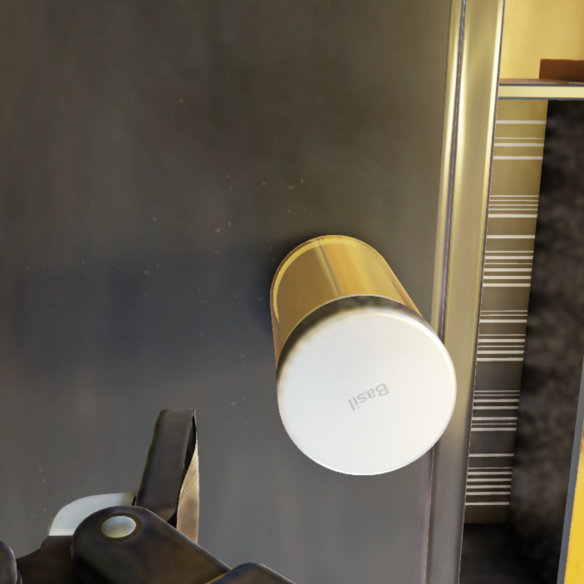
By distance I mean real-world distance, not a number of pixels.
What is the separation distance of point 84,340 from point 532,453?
29.66 inches

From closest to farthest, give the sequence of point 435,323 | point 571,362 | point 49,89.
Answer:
point 49,89 → point 435,323 → point 571,362

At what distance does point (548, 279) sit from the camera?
34.66 inches

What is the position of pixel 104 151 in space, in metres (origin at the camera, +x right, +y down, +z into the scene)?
(-0.062, -0.046, 0.268)

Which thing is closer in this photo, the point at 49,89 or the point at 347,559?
the point at 49,89

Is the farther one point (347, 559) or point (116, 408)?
point (347, 559)

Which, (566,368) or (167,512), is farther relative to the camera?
(566,368)

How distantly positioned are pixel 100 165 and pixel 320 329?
114 millimetres

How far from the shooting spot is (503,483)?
1009mm

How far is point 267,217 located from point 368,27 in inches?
2.75

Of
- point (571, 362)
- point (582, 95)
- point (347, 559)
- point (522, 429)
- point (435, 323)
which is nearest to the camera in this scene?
point (435, 323)

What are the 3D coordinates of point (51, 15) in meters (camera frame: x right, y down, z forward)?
(-0.076, -0.087, 0.255)

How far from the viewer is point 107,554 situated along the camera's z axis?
0.102 meters

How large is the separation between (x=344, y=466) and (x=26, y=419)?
0.458ft

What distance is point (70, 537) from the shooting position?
115 millimetres

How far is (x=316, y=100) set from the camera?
26.7 cm

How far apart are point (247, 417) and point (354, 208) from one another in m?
0.085

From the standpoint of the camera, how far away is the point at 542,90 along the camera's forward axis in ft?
2.412

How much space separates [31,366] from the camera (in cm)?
28.8

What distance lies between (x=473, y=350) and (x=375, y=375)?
0.111 metres

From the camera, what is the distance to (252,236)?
0.916 feet

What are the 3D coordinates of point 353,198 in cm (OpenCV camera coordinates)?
(2.1, -3.2, 27.7)

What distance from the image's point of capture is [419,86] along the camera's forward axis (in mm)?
268
